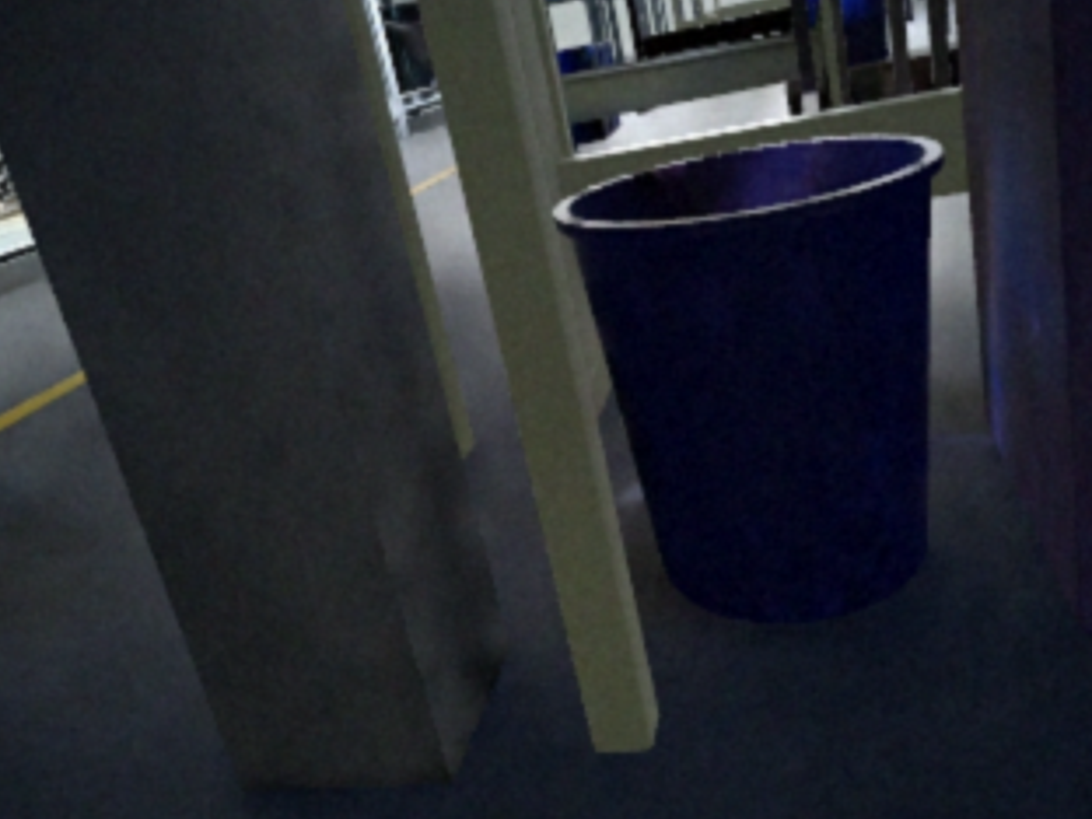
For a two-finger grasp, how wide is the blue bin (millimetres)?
209
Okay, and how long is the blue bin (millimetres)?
362
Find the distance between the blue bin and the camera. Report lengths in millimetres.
600
